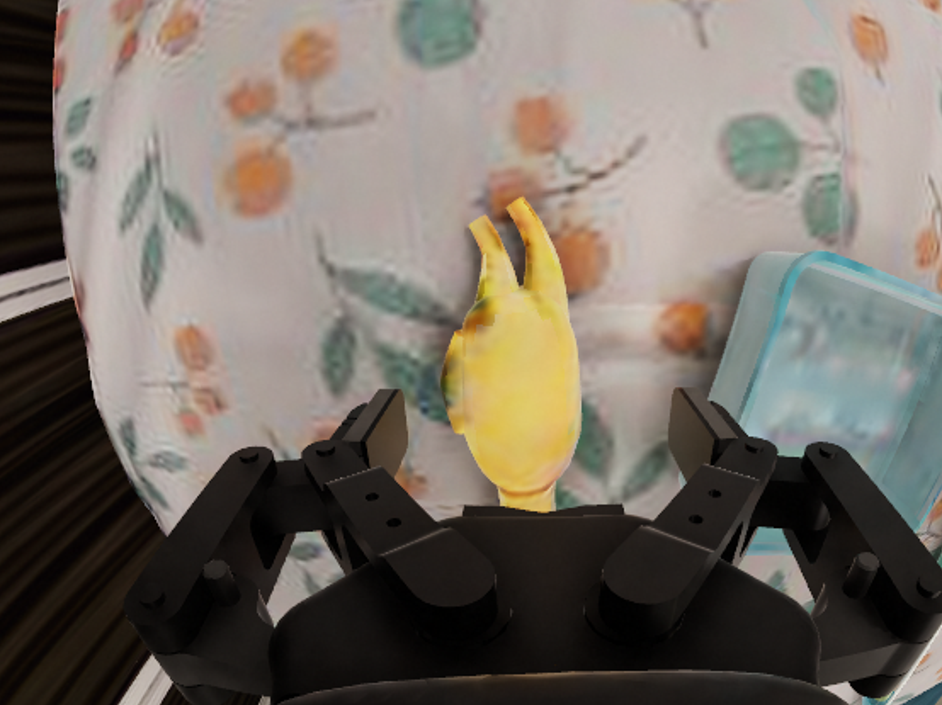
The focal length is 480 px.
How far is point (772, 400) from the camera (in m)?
0.18
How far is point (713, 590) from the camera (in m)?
0.06
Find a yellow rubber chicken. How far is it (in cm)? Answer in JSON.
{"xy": [531, 403], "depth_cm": 14.3}
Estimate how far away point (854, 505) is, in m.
0.07
